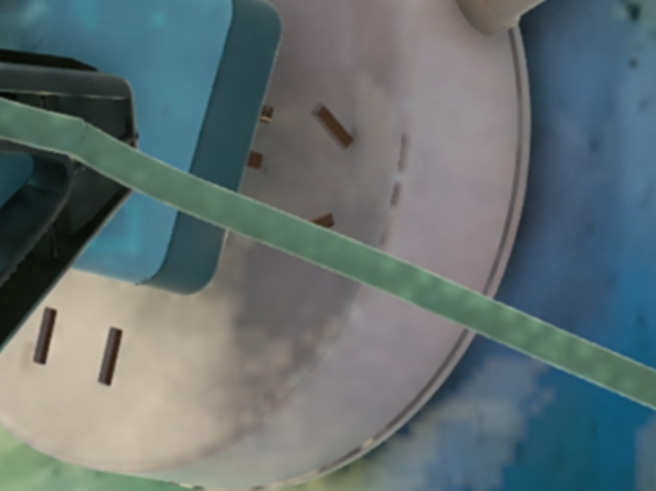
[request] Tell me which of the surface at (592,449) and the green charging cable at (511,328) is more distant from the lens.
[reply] surface at (592,449)
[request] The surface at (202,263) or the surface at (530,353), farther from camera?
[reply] surface at (202,263)
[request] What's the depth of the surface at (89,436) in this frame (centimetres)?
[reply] 39.8
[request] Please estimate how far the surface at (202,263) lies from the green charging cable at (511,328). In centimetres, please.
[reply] 8.0
